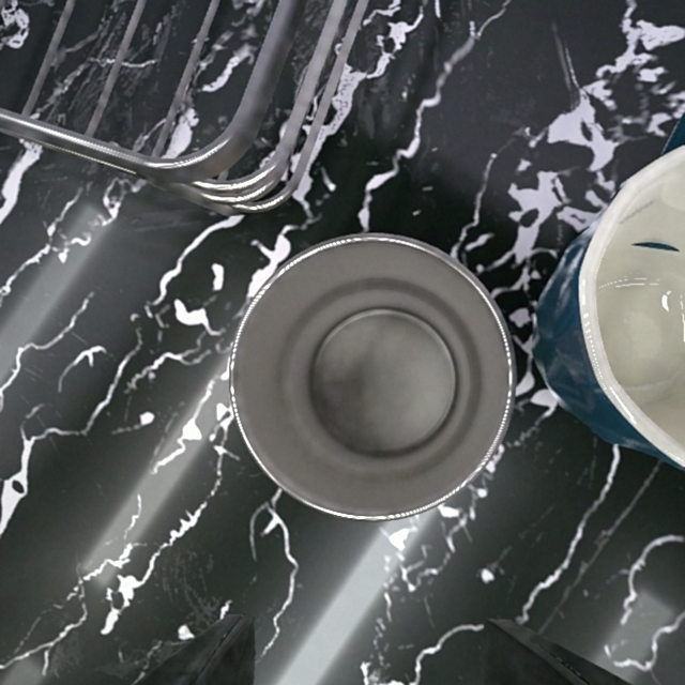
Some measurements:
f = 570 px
hand lateral shift for the silver wire dish rack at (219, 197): left: 0.046 metres
vertical aim offset for the silver wire dish rack, gripper frame: up: 0.035 metres
pixel (467, 428) lateral offset from jaws: right: 0.038 metres
range to pixel (363, 182) from gripper tips: 0.193 metres
remaining fingertip advance to the silver wire dish rack: 0.135 metres
